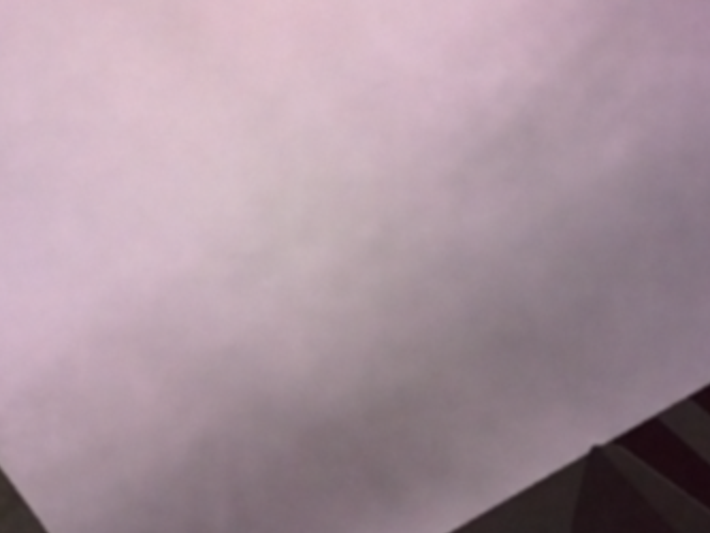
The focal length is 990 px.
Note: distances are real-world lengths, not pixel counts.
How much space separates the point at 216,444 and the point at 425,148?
0.12 m

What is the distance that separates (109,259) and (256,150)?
0.06 meters

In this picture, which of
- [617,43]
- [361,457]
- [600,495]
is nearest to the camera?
[600,495]

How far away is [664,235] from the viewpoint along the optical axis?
365mm

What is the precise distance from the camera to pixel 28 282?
296 millimetres

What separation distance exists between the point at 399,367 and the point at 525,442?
0.208 feet

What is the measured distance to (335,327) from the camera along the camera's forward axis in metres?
0.34

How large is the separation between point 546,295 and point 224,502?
0.440 ft

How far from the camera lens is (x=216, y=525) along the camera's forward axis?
0.35 metres

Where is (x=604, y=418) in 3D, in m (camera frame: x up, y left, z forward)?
(-0.057, -0.094, 0.387)

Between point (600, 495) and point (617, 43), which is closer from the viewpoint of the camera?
point (600, 495)

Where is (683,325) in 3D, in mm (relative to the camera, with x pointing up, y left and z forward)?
(-22, -122, 382)

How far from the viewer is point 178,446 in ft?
1.09

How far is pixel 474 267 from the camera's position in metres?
0.34

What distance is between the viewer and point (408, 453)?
14.33 inches

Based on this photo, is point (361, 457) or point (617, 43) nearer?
point (617, 43)

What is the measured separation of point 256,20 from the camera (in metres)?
0.29

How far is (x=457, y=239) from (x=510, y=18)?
0.07 meters

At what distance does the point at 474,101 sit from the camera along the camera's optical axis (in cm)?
32.3

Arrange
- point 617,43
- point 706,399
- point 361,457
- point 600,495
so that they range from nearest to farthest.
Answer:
point 600,495 < point 617,43 < point 361,457 < point 706,399

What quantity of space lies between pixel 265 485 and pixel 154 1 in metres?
0.17

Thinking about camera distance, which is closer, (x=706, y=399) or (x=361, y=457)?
(x=361, y=457)

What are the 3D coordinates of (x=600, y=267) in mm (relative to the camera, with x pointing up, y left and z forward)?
(0, -87, 361)
